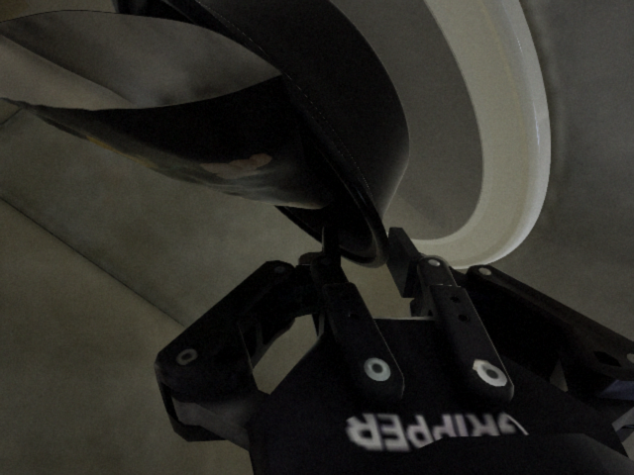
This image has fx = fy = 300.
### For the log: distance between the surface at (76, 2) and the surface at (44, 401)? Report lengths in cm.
27.9 centimeters

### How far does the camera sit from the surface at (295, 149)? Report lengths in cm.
8.5 centimeters

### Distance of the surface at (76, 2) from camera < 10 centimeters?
no

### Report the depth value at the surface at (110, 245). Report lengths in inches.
12.6 inches

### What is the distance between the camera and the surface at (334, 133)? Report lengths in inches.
4.0 inches

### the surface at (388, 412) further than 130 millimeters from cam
no

